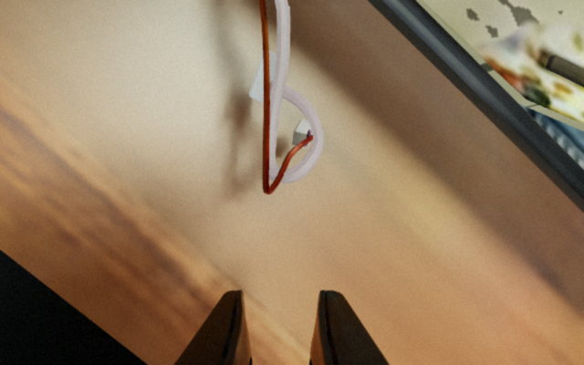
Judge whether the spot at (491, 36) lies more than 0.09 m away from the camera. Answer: Yes.
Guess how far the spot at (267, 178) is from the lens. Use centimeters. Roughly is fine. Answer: Roughly 12 cm.
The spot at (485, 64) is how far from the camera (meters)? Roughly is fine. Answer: Roughly 0.17 m.
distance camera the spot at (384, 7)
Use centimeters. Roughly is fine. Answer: Roughly 13 cm.
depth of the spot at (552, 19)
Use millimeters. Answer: Roughly 171 mm.
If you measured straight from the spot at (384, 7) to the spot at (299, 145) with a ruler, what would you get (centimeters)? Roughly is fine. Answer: Roughly 4 cm.
